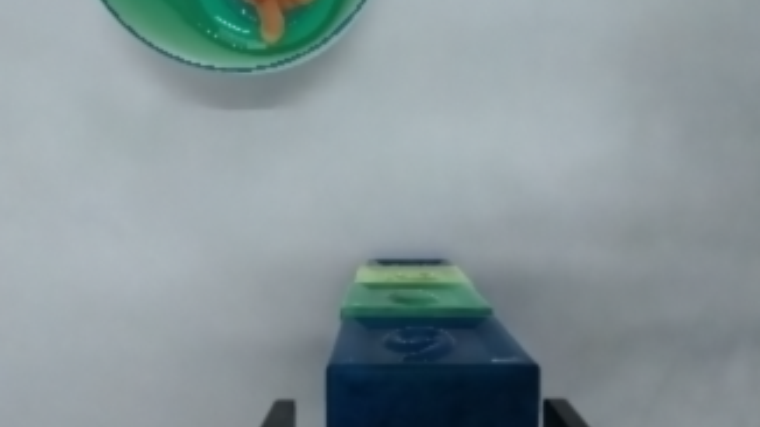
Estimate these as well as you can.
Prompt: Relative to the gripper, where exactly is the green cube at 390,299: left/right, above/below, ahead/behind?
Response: 0.3 inches left, 1.0 inches up, 2.0 inches forward

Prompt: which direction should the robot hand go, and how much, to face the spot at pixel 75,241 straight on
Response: 8.3 inches left, 1.4 inches up

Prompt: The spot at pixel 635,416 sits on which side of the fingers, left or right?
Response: Right

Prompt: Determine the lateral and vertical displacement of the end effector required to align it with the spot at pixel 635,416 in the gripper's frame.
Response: 6.2 inches right, 3.3 inches down

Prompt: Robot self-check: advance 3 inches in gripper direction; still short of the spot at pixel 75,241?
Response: Yep

